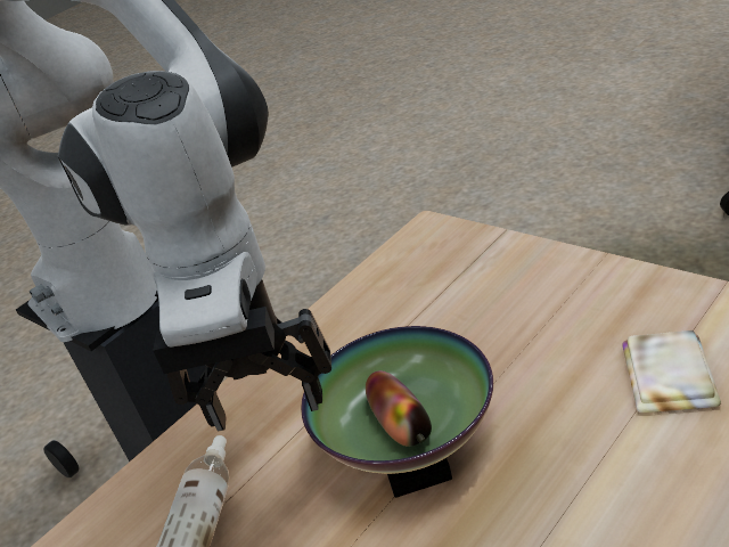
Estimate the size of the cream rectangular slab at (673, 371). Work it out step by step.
Actual size ~ 8.0 cm
Edge pixels: (628, 375), (709, 368)
Size in pixels = sqrt((709 - 628)**2 + (375 - 368)**2) = 81 px
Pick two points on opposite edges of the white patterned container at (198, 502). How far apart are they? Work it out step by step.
Actual size ~ 4.9 cm
Edge pixels: (175, 494), (220, 510)
Size in pixels = sqrt((220 - 175)**2 + (510 - 494)**2) = 48 px
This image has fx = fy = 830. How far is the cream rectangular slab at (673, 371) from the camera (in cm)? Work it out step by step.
Distance from the camera = focal length * actual size / size in pixels = 830 * 8.0 / 81 = 82.0 cm
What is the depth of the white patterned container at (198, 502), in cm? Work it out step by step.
Distance from the camera = focal length * actual size / size in pixels = 830 * 4.9 / 48 = 84.7 cm
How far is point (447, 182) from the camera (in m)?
2.239
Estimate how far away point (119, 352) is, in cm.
118.4
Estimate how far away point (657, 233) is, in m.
1.850
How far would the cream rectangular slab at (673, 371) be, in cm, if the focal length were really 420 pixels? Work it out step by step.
Distance from the camera = focal length * actual size / size in pixels = 420 * 8.0 / 81 = 41.5 cm
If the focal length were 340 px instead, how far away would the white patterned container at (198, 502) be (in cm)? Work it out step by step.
Distance from the camera = focal length * actual size / size in pixels = 340 * 4.9 / 48 = 34.7 cm
